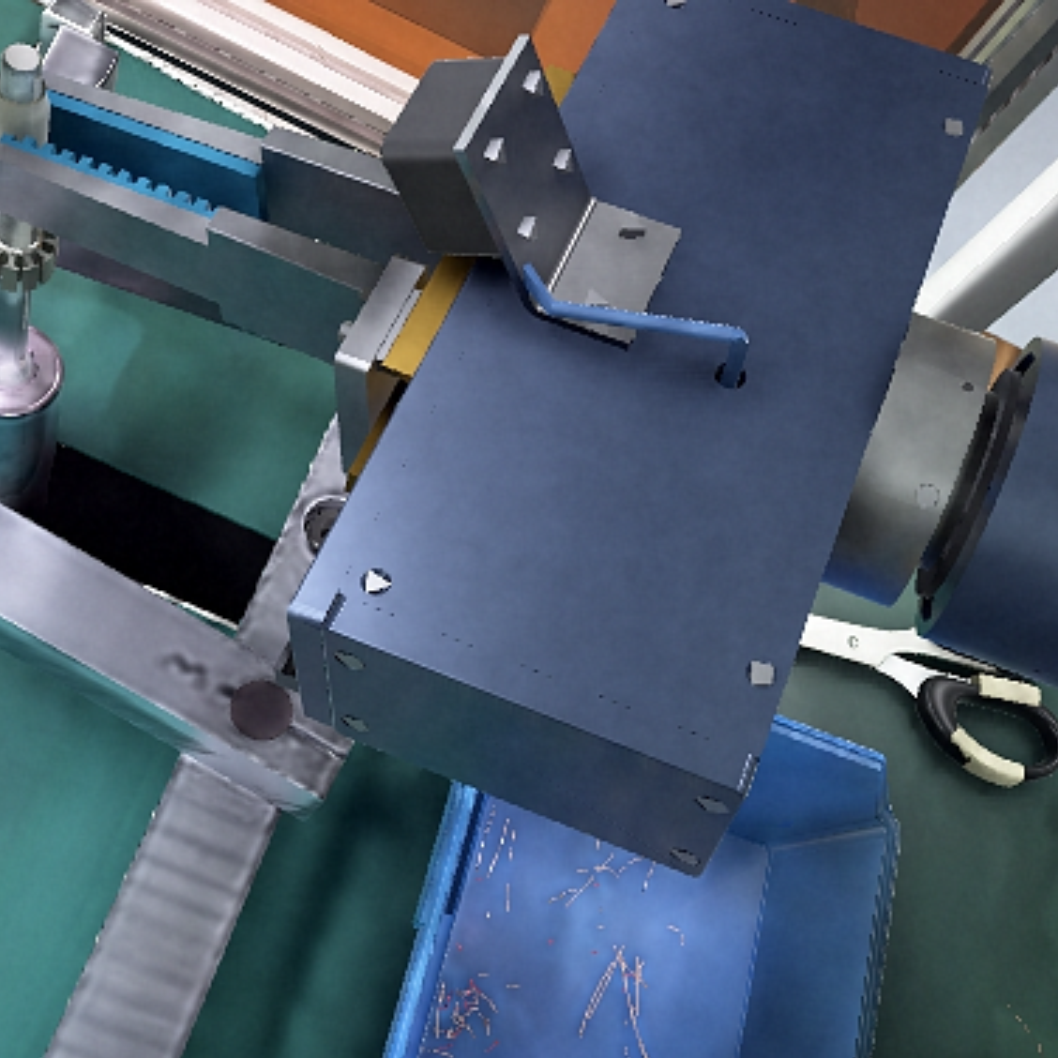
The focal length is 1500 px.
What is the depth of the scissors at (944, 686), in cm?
49.6
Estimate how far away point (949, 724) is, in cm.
48.5
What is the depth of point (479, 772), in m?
0.249
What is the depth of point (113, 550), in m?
0.489
